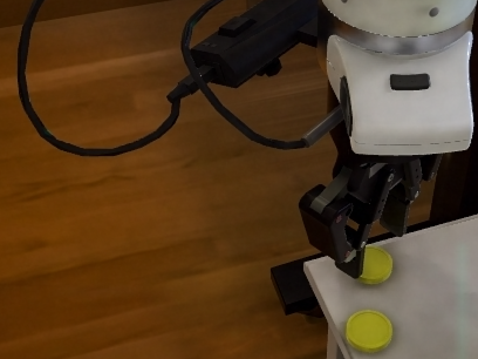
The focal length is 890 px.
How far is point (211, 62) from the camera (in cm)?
52.8
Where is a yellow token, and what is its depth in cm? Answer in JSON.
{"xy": [367, 334], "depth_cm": 62.6}
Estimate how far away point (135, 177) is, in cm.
158.9
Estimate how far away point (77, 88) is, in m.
1.74
